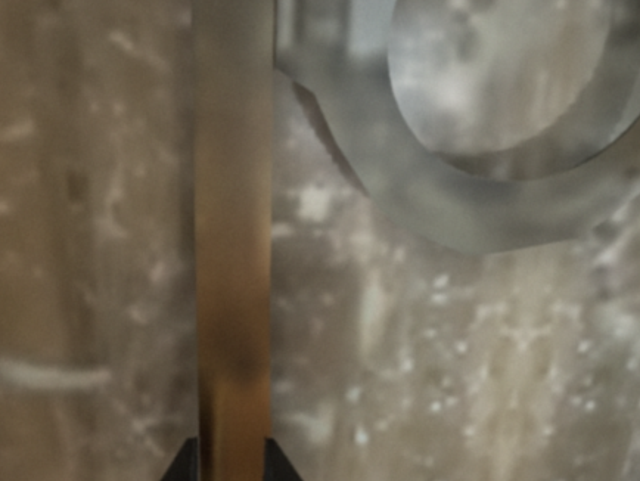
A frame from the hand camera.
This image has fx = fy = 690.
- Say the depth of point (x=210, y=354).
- Close to 0.090 meters.
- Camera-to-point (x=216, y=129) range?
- It's about 0.081 meters away.
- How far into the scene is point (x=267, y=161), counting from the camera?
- Roughly 0.083 meters from the viewpoint.
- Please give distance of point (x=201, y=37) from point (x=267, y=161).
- Straight line: 0.016 meters.
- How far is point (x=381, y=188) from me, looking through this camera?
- I'd say 0.088 meters.
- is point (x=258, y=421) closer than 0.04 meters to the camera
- no
